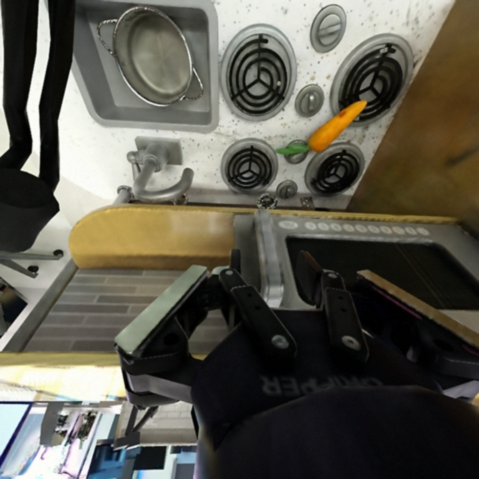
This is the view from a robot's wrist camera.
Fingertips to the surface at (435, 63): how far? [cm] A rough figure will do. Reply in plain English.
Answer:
It measures 44 cm.
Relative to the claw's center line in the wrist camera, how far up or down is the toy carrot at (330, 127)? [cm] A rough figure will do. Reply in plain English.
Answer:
Offset is 14 cm up.
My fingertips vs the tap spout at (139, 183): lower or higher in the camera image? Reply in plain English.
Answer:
The fingertips are lower in the camera image.
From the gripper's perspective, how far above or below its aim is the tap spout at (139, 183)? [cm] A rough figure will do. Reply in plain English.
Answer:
Approximately 5 cm up.
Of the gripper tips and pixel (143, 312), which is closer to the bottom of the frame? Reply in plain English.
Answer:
Pixel (143, 312) is closer to the bottom edge than the gripper tips.
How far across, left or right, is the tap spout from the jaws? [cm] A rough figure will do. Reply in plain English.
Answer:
19 cm to the left.
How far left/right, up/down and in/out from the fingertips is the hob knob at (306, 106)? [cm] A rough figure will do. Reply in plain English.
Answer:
The hob knob at (306, 106) is 11 cm to the right, 18 cm up and 29 cm forward.
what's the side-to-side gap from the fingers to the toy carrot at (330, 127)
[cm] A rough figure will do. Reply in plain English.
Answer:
Roughly 15 cm to the right.
